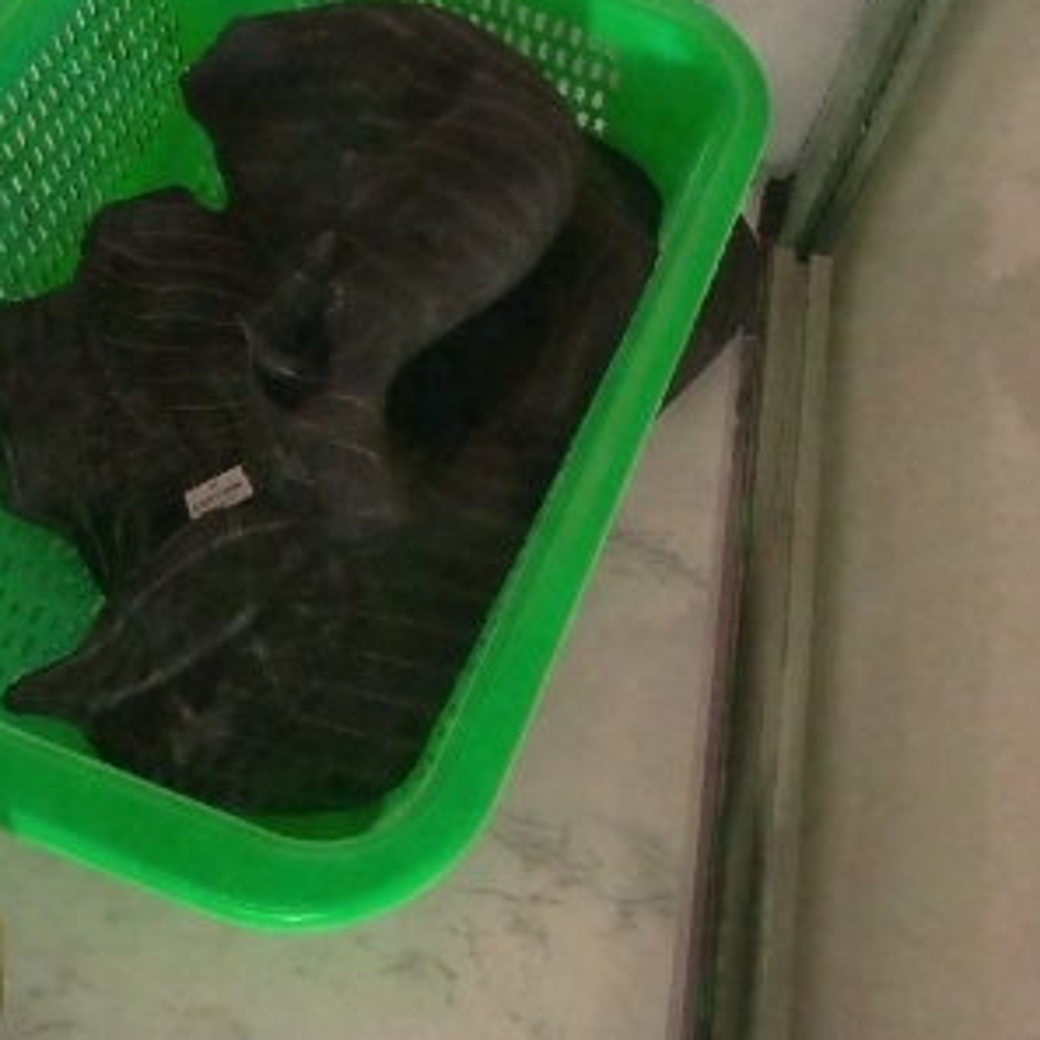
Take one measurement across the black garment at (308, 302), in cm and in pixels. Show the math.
Real span ≈ 27.2 cm
Edges: (94, 748), (449, 10)
Span in pixels = √((449 - 94)² + (748 - 10)²) = 819 px
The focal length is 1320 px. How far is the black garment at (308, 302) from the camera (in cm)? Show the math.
Depth = focal length × real span / span in pixels = 1320 × 27.2 / 819 = 43.8 cm
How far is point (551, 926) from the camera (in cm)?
44.7
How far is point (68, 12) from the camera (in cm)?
47.2
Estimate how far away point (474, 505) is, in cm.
42.8
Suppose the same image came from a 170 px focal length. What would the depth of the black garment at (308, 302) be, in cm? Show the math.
Depth = focal length × real span / span in pixels = 170 × 27.2 / 819 = 5.6 cm
